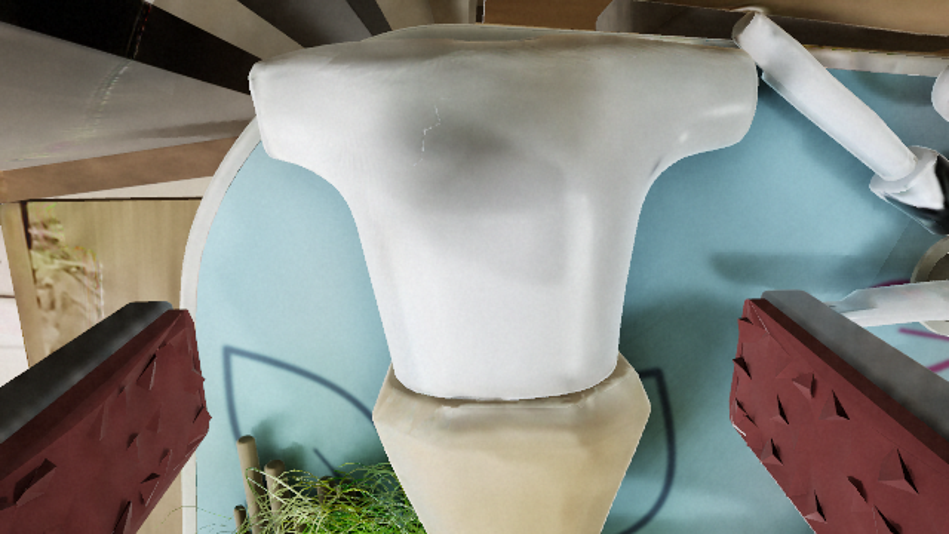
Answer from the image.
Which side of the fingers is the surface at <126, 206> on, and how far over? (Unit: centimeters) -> 22.7 centimetres to the left
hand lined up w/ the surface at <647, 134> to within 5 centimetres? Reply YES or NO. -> YES
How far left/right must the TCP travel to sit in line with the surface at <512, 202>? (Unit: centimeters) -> 0.6 centimetres to the right
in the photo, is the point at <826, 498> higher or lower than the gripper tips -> lower
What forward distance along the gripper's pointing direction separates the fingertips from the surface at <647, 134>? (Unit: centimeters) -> ~2.9 centimetres
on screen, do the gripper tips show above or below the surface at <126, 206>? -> below
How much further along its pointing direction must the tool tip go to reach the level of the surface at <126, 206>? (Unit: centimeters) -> ~32.9 centimetres
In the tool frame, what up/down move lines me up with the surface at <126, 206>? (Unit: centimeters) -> 5.3 centimetres down
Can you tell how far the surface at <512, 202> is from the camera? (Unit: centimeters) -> ~8.9 centimetres
